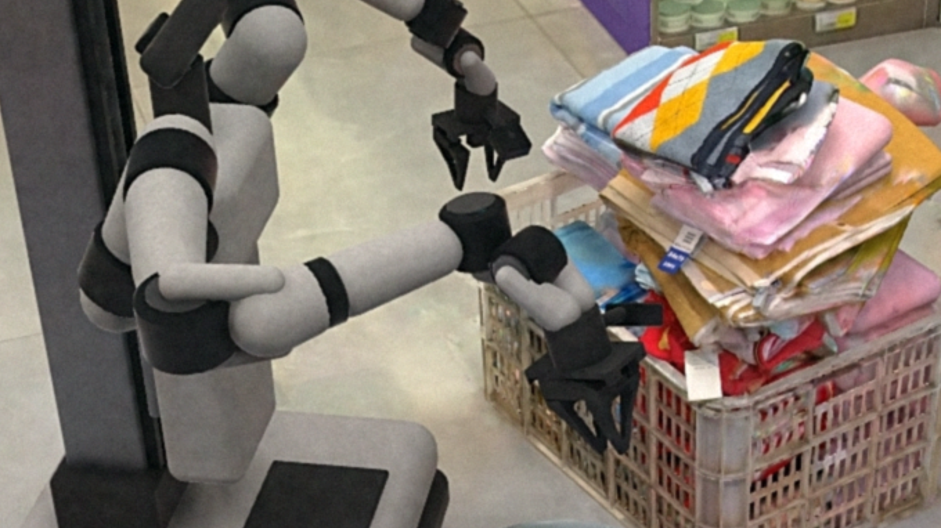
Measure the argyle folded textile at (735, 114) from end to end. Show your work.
True size: about 24.5 cm
Edge pixels: (624, 118), (835, 112)
Size in the image = sqrt((835 - 624)^2 + (118 - 112)^2) = 211 px
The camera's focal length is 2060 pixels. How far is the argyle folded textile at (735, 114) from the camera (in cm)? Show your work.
Distance from the camera = focal length * true size / size in the image = 2060 * 24.5 / 211 = 239.2 cm
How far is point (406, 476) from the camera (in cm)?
254.4
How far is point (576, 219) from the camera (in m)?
2.955
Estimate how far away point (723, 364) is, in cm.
244.7
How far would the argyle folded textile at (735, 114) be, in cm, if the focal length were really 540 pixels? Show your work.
Distance from the camera = focal length * true size / size in the image = 540 * 24.5 / 211 = 62.7 cm
